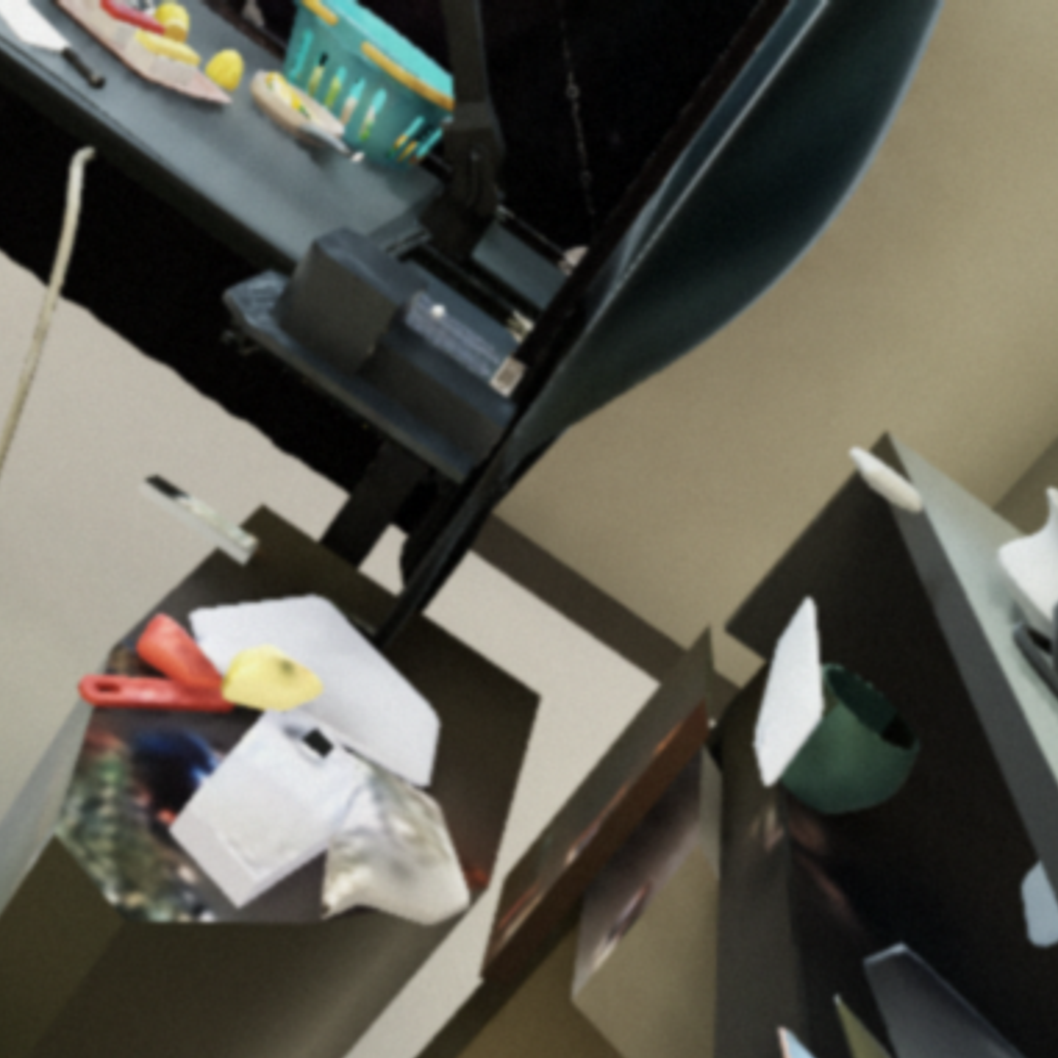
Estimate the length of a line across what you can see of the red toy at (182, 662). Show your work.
True size ≈ 6.8 cm
Edges: (147, 627), (208, 688)
Size in pixels = √((208 - 147)² + (688 - 627)²) = 86 px
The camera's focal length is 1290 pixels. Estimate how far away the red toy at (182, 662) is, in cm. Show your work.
Distance from the camera = focal length · true size / size in pixels = 1290 · 6.8 / 86 = 102.0 cm
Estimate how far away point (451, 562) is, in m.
1.38
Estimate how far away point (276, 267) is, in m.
1.16
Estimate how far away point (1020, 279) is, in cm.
255.8
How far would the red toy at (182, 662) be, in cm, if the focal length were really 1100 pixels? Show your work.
Distance from the camera = focal length · true size / size in pixels = 1100 · 6.8 / 86 = 87.0 cm
